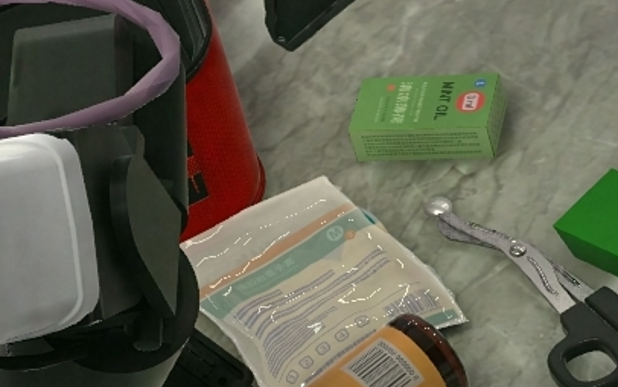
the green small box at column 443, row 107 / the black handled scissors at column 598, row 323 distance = 15 centimetres
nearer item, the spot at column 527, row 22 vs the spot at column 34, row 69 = the spot at column 34, row 69
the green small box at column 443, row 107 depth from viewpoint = 130 centimetres
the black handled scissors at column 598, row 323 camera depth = 120 centimetres
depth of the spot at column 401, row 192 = 130 centimetres
